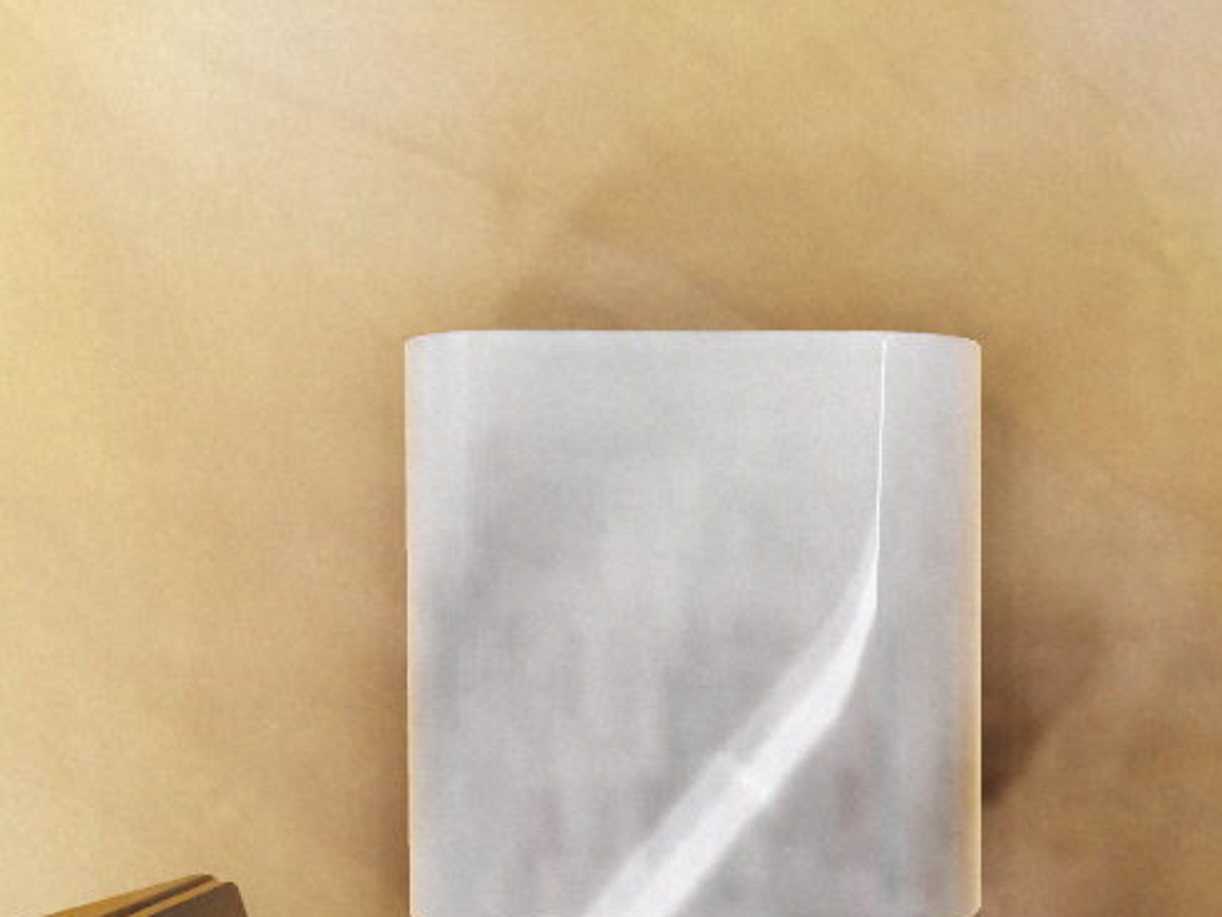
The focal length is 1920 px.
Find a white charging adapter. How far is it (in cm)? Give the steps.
Position in the image: (724, 605)
Edge pixels: (407, 721), (981, 721)
Apparent span = 981 - 407 = 574 px
Actual span ~ 4.1 cm
Depth = focal length * actual span / apparent span = 1920 * 4.1 / 574 = 13.7 cm
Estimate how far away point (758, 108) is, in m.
0.160
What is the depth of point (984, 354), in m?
0.162
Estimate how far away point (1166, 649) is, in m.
0.163
